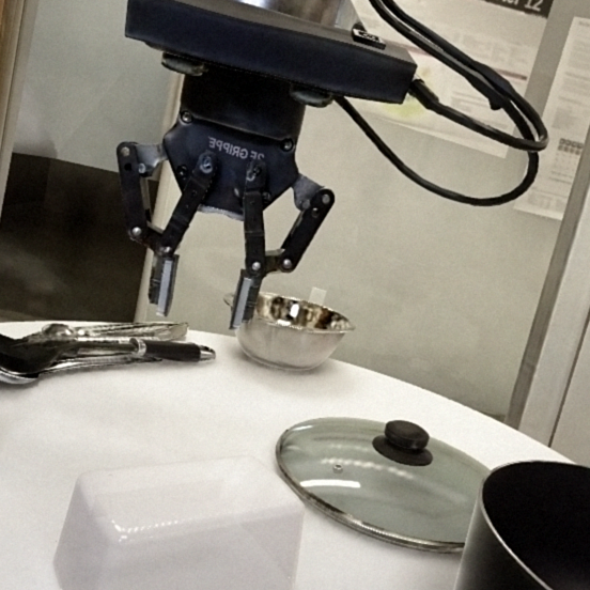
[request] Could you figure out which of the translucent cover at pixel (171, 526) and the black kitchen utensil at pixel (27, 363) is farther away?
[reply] black kitchen utensil
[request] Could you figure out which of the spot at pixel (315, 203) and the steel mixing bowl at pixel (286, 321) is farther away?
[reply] steel mixing bowl at pixel (286, 321)
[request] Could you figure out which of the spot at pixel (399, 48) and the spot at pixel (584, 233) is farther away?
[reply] spot at pixel (584, 233)
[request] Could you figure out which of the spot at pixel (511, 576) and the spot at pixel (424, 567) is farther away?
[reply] spot at pixel (424, 567)
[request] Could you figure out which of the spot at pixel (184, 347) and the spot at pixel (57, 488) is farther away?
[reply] spot at pixel (184, 347)
